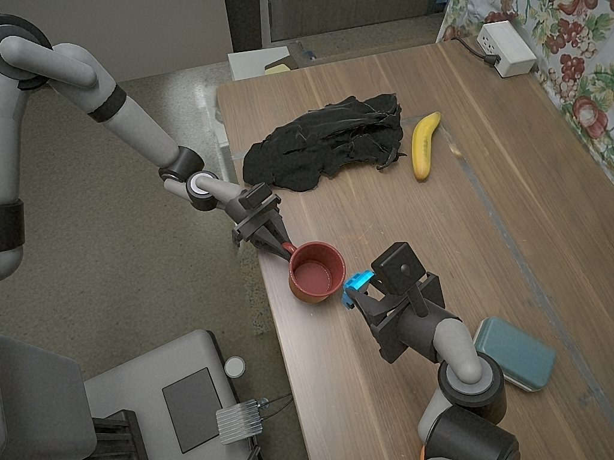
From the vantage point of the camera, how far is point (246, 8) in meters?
2.02

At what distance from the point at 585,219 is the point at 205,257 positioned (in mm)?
1321

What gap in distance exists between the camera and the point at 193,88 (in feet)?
6.96

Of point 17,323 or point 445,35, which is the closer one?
point 445,35

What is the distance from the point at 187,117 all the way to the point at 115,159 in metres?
0.40

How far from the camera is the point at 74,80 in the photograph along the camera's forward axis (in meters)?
0.55

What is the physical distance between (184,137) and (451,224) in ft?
5.02

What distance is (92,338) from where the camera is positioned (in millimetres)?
1541

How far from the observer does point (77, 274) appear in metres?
1.66

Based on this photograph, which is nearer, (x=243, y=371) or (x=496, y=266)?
(x=496, y=266)

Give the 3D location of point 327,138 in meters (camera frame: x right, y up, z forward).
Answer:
(0.041, 0.181, 0.813)

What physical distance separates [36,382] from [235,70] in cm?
148.4

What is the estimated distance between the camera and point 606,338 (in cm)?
70.2

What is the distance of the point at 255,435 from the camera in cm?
107.0

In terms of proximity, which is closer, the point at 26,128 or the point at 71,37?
the point at 71,37

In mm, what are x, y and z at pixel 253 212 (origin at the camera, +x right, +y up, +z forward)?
(-89, 30, 686)

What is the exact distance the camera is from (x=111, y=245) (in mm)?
1716
